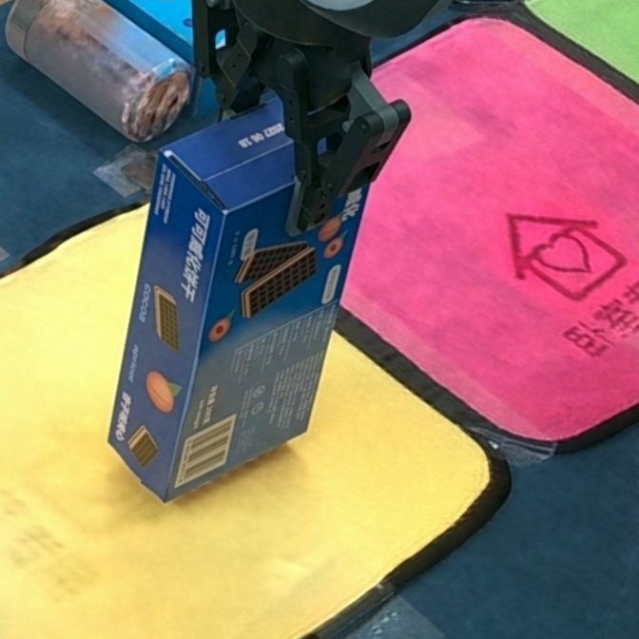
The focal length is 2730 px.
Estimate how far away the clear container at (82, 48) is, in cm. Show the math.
True span ≈ 10.5 cm
Opposite edges: (39, 11), (178, 115)
Span in pixels = √((178 - 39)² + (115 - 11)²) = 174 px
Distance from the camera = focal length × true span / span in pixels = 2730 × 10.5 / 174 = 164.7 cm
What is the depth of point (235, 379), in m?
1.381
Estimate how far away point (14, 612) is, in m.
1.380
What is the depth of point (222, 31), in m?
1.653
